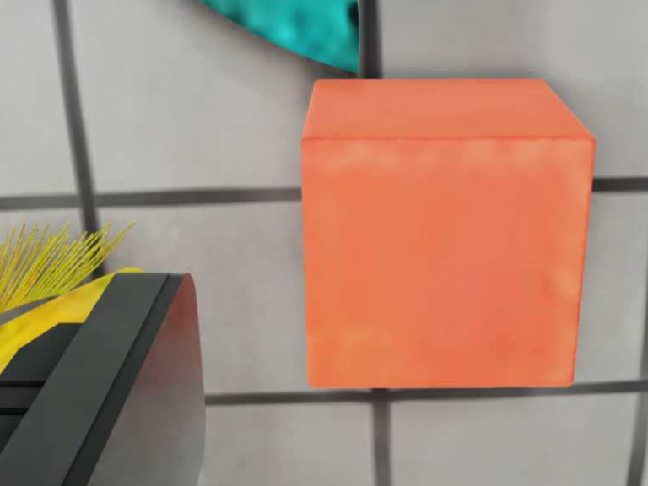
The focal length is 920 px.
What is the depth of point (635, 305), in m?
0.158
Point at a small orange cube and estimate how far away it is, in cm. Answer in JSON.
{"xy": [468, 225], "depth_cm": 11.4}
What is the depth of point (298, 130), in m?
0.146
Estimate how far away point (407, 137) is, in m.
0.110
